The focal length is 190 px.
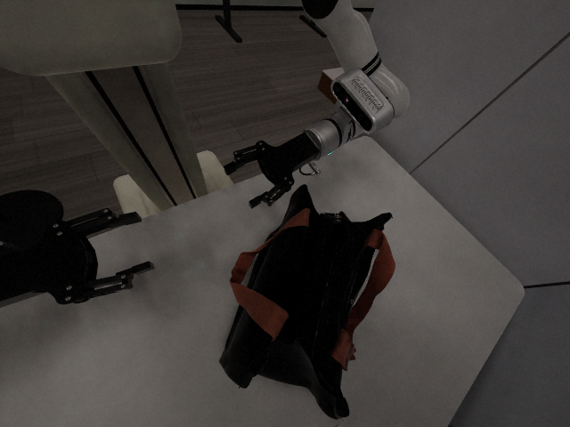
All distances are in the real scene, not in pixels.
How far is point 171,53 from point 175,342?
429 millimetres

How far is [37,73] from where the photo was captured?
0.211 m

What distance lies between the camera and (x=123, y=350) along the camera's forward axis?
286mm

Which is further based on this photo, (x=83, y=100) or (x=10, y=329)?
(x=83, y=100)

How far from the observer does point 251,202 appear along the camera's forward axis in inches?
10.88

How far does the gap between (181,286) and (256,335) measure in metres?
0.223

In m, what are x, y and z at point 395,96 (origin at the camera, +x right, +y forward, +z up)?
(0.198, 0.336, 0.209)

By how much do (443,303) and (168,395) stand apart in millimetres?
536

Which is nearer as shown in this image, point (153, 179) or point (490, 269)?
point (490, 269)

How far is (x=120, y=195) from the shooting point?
0.846 m

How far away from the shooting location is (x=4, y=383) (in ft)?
0.820

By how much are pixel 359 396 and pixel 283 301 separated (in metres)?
0.267

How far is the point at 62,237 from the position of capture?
20.1 centimetres

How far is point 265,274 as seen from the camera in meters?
0.241

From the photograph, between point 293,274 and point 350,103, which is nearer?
point 293,274

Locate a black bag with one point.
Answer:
(313, 238)

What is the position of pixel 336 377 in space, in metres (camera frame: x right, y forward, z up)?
(0.044, 0.163, -0.142)

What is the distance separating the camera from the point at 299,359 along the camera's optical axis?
231 mm
